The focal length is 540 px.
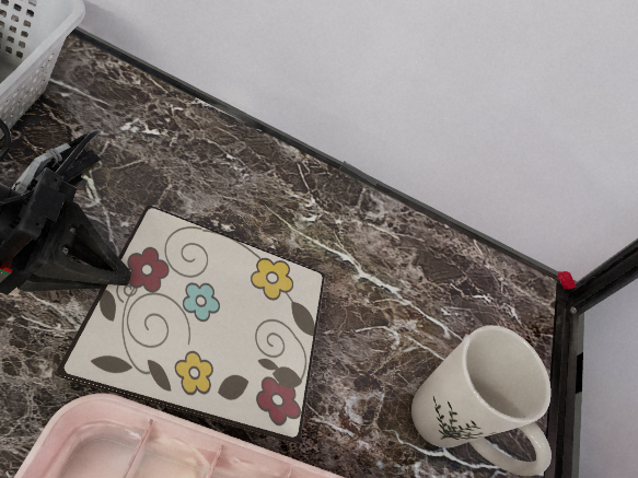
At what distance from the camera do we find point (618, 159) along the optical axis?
2.081ft

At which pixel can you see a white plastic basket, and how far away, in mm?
[51,1], 631 mm

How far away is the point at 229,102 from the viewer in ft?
2.58

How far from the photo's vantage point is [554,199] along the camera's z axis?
27.93 inches

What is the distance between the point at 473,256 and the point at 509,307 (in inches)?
3.43

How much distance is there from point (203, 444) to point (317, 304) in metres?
0.20

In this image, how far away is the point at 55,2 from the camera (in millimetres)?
631

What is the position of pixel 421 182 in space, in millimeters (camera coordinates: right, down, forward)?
(150, -80, 768)

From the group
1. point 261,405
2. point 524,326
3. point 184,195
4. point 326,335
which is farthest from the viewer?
point 524,326

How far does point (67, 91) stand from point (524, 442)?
68.6cm

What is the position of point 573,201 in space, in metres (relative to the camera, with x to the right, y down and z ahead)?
(0.345, -0.049, 0.701)

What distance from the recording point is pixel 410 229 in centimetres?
73.2

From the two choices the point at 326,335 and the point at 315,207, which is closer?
the point at 326,335

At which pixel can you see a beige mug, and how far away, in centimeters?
(470,408), 46.8 centimeters

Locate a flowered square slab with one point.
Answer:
(233,306)

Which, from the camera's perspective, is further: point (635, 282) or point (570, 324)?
point (570, 324)

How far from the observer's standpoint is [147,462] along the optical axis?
0.48 meters

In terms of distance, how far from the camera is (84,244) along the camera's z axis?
1.623 ft

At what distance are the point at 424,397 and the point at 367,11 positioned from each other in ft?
1.41

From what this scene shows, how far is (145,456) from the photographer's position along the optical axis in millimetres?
479
